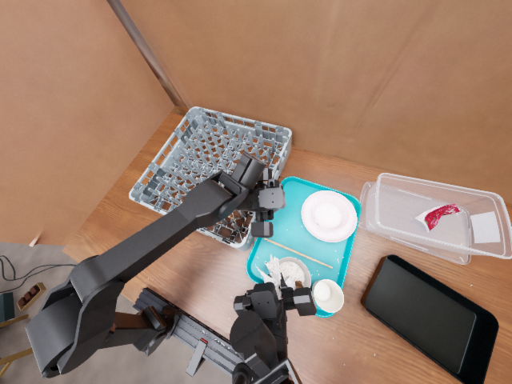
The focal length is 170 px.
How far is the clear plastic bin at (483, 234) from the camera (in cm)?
51.0
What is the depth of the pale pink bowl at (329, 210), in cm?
59.0
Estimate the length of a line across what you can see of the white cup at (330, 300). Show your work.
True span ≈ 9.4 cm
Opposite edges: (323, 279), (334, 312)
Span in the image = √((334 − 323)² + (312 − 279)²) = 35 px
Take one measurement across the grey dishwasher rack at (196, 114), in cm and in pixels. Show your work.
True span ≈ 59.5 cm
Opposite edges: (144, 171), (285, 127)
Span in the image = √((285 − 144)² + (171 − 127)²) = 148 px
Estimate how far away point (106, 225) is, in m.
0.70
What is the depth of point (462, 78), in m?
0.34
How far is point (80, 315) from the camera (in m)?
0.18
